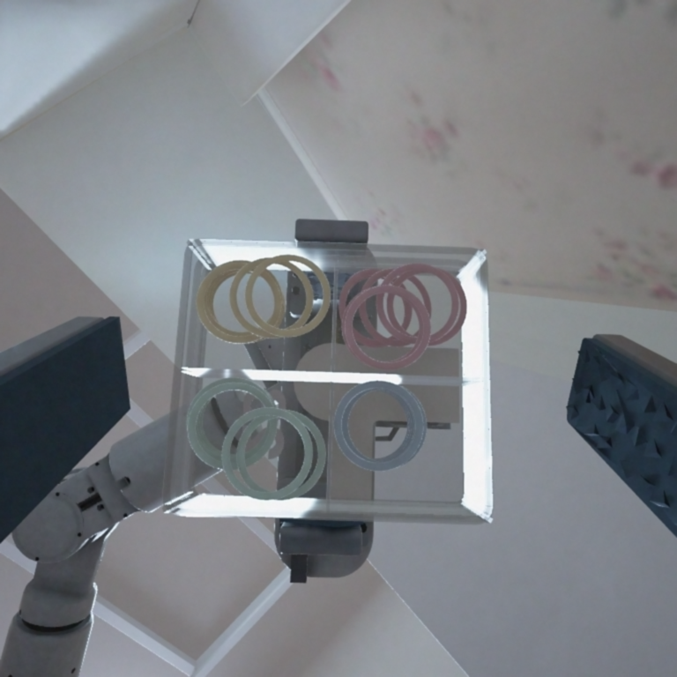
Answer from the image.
Q: is the camera less than 8.9 inches away from the small clear plastic box near 271,414
(Y/N)
A: Y.
Q: How far does the camera sit from the spot at pixel 646,494? Report lengths in inches. No need to be exact. Tell me briefly.
A: Estimated at 3 inches.
Q: How far away from the viewer does the spot at pixel 286,558 sit? Report lengths in inches. No need to be exact. Tell me briefly.
A: Roughly 8 inches from the viewpoint.
Q: Estimate depth: the spot at pixel 628,419. Report lengths in inches. No need to be exact. Tell me briefly.
A: Around 3 inches.
Q: i need the depth for the spot at pixel 13,658
Report lengths in inches. No need to be exact. Tell me briefly.
A: About 17 inches from the camera.
